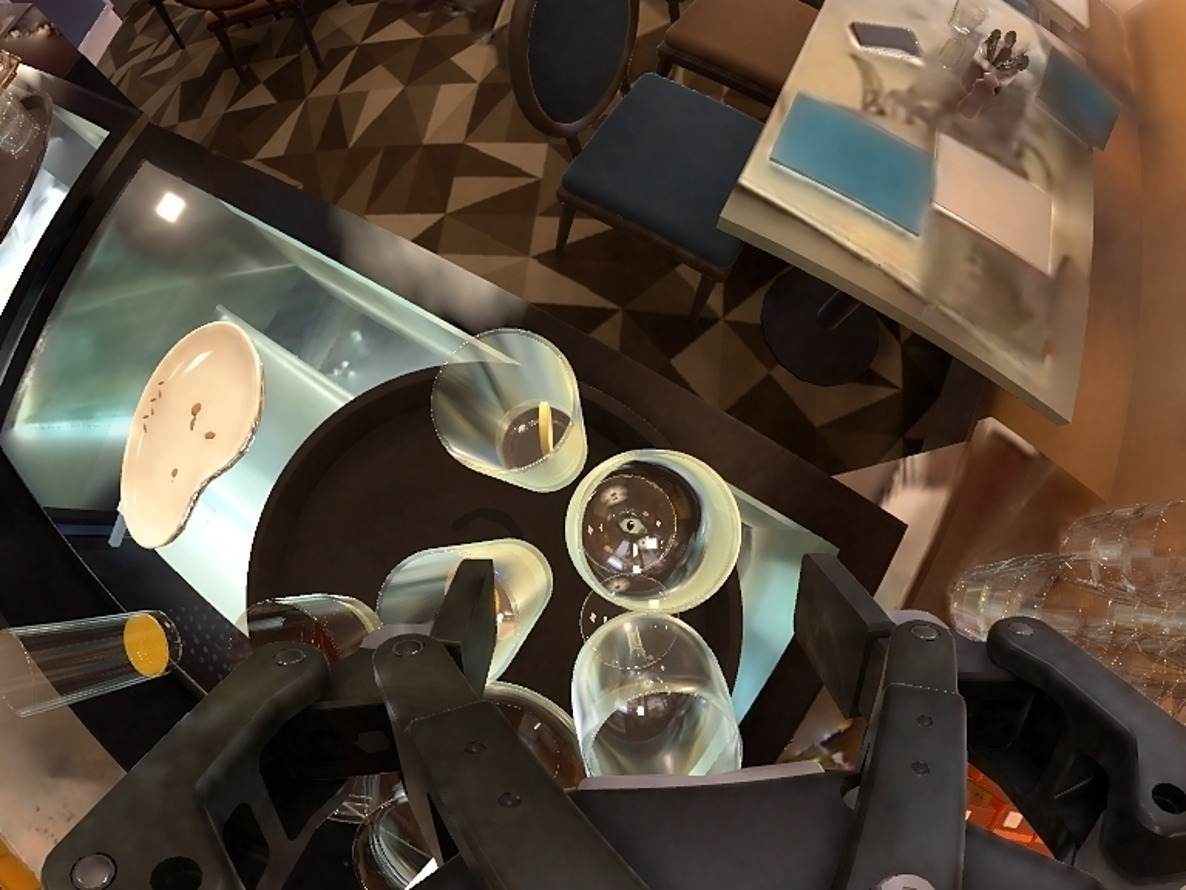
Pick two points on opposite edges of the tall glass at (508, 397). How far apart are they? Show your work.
True span ≈ 6.2 cm
Edges: (508, 329), (508, 481)
Apparent span = 481 − 329 = 152 px
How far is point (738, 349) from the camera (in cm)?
164.6
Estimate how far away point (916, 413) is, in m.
1.607
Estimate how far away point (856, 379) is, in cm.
162.6
